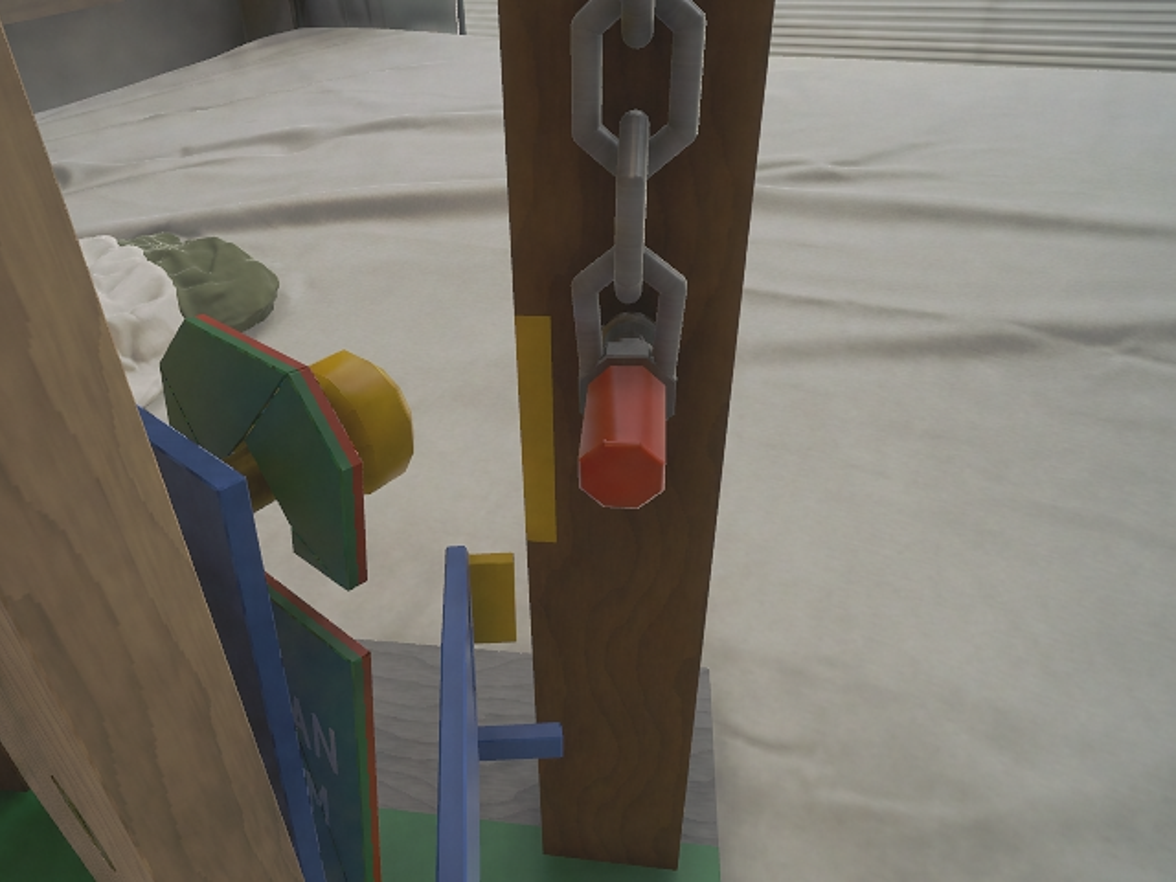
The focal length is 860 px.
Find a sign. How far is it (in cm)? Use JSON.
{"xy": [212, 364], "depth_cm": 13.3}
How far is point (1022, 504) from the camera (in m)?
0.353
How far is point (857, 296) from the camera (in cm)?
49.6
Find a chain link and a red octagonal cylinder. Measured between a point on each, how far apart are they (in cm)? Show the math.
Chain link: at (684, 19), depth ~ 9.5 cm
Red octagonal cylinder: at (634, 441), depth ~ 10.7 cm
Gap across the image ~ 4.7 cm
Depth gap = 10.7 - 9.5 = 1.2 cm
Straight-line distance = sqrt(gap across the image**2 + depth gap**2) = sqrt(4.7**2 + 1.2**2) = 4.9 cm
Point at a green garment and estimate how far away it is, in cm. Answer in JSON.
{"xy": [228, 291], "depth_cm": 52.6}
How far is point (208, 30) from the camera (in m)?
1.407
